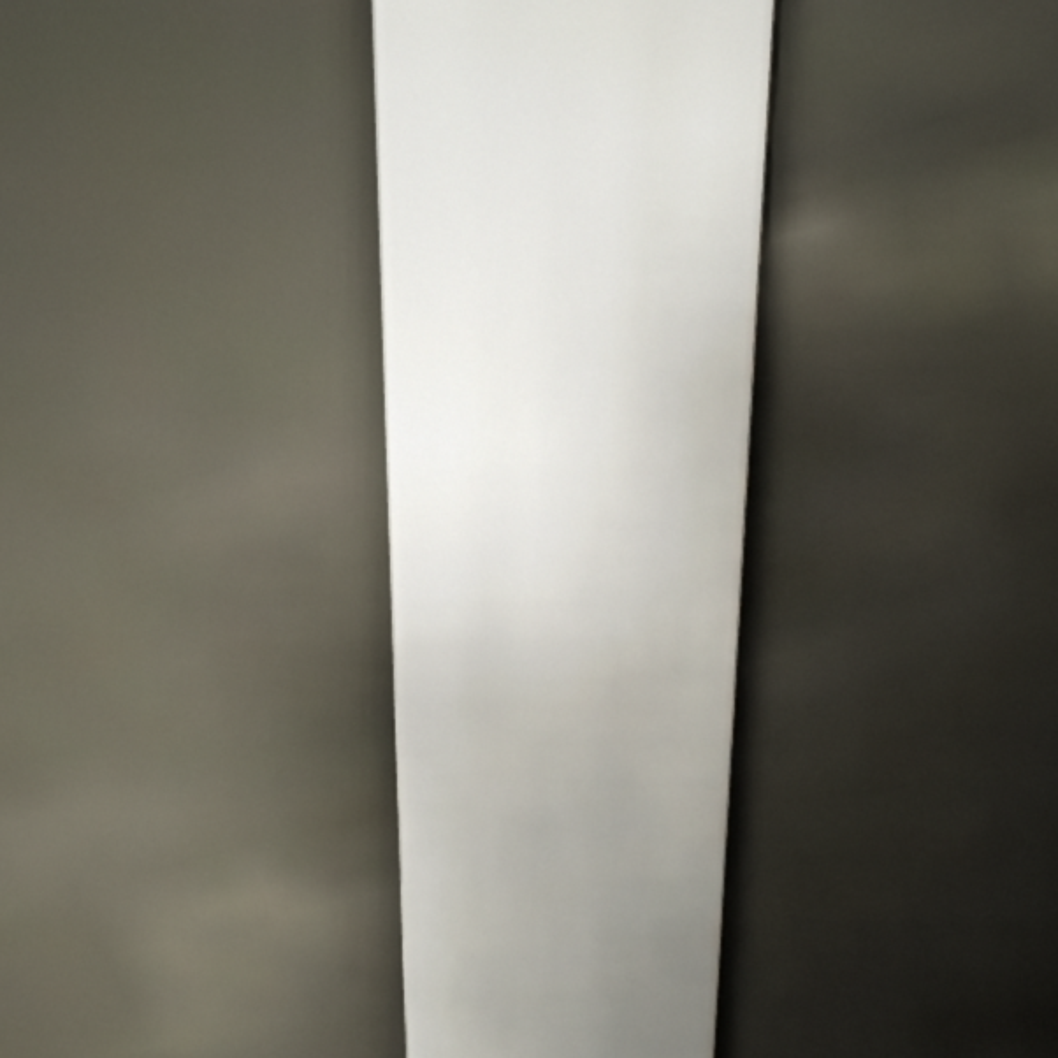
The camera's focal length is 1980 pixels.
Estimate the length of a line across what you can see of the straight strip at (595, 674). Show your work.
Physical span: about 1.4 cm
Edges: (393, 674), (735, 674)
Span in pixels = 735 - 393 = 342 px
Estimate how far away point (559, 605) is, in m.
0.080
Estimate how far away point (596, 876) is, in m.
0.086
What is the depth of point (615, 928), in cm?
8.8
